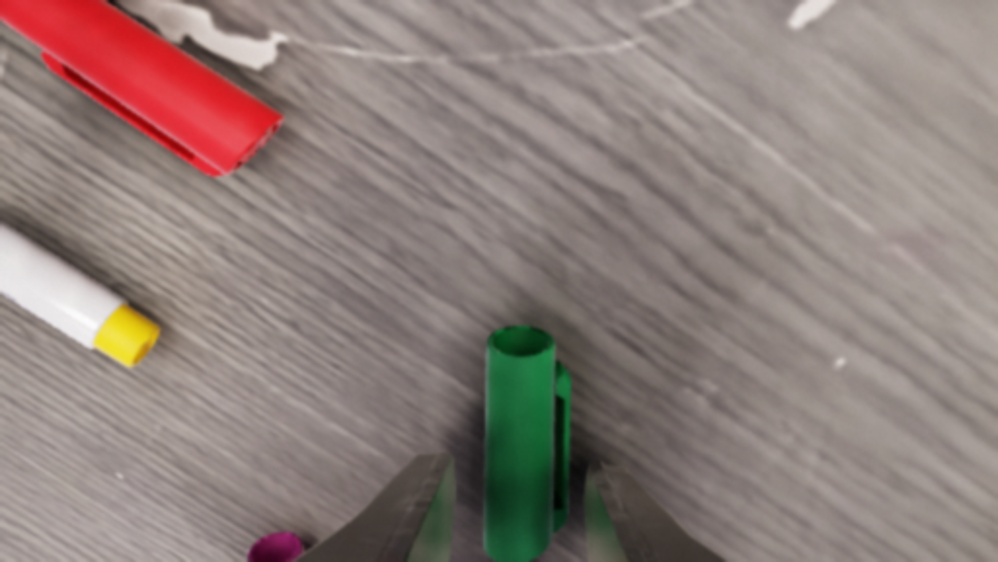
Prompt: Please report the distance between the fingertips and the white pen seen at x=135, y=336.
Response: About 0.069 metres.

Prompt: Measured only along the gripper's pointing direction, how far away from the fingertips is the red pen cap seen at x=193, y=129?
Response: About 0.022 metres.

Prompt: Is the pointing axis of your fingers within 0.04 metres of the spot at x=90, y=252? True or false?
Response: False.

